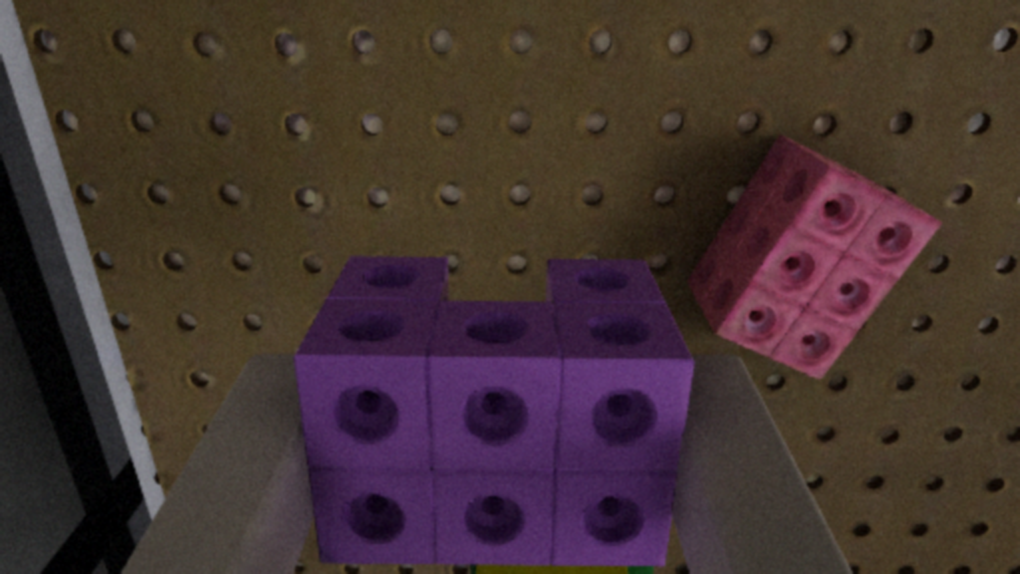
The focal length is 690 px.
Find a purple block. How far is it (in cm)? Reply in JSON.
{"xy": [447, 409], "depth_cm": 10.5}
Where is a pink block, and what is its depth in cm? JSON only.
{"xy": [813, 210], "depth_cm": 20.0}
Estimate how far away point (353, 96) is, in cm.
22.7
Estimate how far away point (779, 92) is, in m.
0.225
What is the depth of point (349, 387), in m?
0.103
